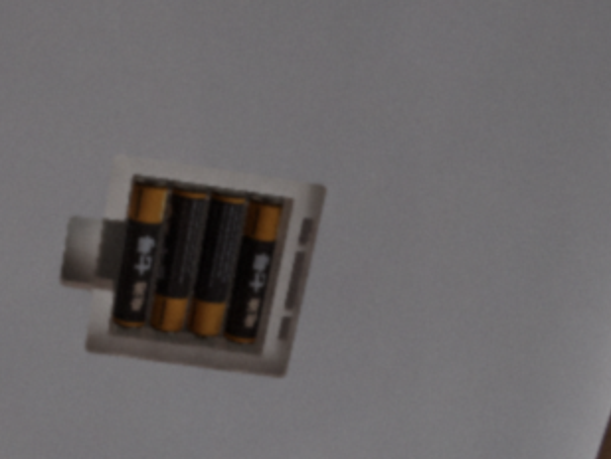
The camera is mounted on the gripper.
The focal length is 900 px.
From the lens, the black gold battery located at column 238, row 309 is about 26.5cm away.
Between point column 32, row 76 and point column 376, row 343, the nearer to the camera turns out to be point column 32, row 76.
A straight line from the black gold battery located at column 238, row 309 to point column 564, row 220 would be 9.6cm long.
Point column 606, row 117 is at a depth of 27.0cm.
